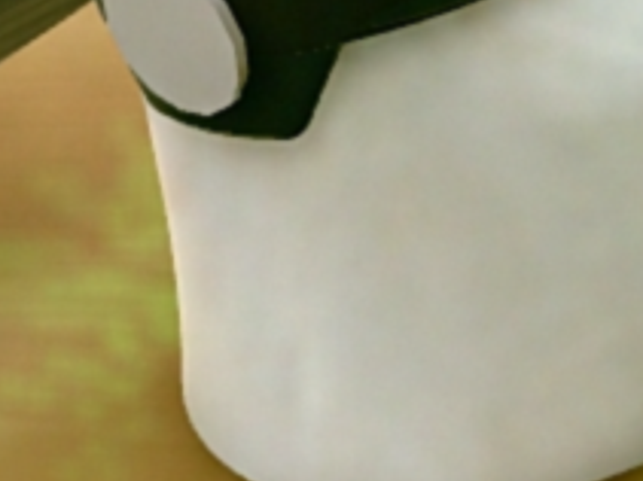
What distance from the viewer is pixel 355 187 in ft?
1.203

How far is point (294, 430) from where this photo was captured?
0.401 meters

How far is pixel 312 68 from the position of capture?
0.351 metres

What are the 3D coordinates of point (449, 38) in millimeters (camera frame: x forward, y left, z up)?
(352, -23, 37)

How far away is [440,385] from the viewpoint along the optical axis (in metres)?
0.383

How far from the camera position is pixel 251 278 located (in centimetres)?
39.0

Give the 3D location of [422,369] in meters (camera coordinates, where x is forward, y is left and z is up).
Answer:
(0.382, -0.020, -0.026)

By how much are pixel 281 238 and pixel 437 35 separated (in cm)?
5.5

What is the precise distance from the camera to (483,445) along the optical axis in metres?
0.386

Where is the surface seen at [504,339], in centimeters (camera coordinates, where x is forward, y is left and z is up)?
(37.8, -3.6, -2.0)

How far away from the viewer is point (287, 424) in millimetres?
402

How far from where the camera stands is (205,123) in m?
0.372

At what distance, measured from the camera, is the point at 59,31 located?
0.650m
